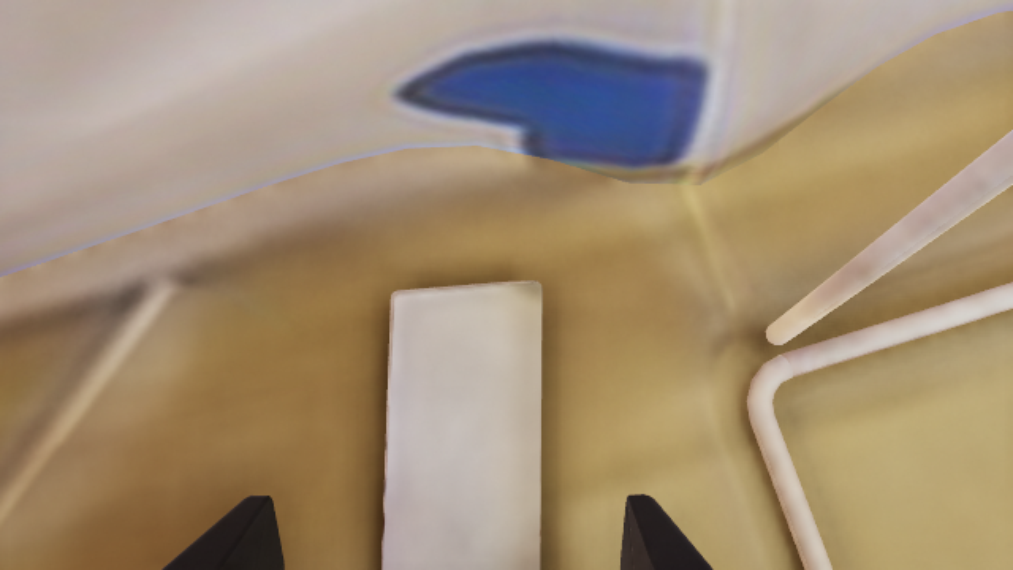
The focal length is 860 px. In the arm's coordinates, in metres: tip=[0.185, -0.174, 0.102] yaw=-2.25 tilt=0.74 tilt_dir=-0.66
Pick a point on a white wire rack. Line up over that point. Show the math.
White wire rack: at (779, 478)
Spot straight below the gripper: (462, 521)
Error right in the image: about 0.051 m
Error up in the image: about 0.007 m
Image right, in the arm's axes = (cos(yaw), sin(yaw)) = (cos(-2.25), sin(-2.25)) = (-0.628, -0.778)
Image up, in the arm's axes = (-sin(yaw), cos(yaw)) = (0.778, -0.628)
Move = error right * image right + error up * image up = 0.051 * (-0.628, -0.778) + 0.007 * (0.778, -0.628) = (-0.027, -0.044) m
Target = tip + move = (0.185, -0.174) + (-0.027, -0.044) = (0.158, -0.218) m
Length of the move = sqrt((-0.027)^2 + (-0.044)^2) = 0.052 m
Lined up before moving (within 0.02 m)? 0.052 >= 0.02, so no
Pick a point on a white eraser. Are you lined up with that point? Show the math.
White eraser: at (480, 450)
Spot straight below the gripper: (462, 521)
Error right in the image: about 0.003 m
Error up in the image: about 0.011 m
Image right, in the arm's axes = (cos(yaw), sin(yaw)) = (cos(-2.25), sin(-2.25)) = (-0.628, -0.778)
Image up, in the arm's axes = (-sin(yaw), cos(yaw)) = (0.778, -0.628)
Move = error right * image right + error up * image up = 0.003 * (-0.628, -0.778) + 0.011 * (0.778, -0.628) = (0.007, -0.009) m
Target = tip + move = (0.185, -0.174) + (0.007, -0.009) = (0.192, -0.183) m
Length of the move = sqrt(0.007^2 + (-0.009)^2) = 0.011 m
Lined up (within 0.02 m)? 0.011 < 0.02, so yes
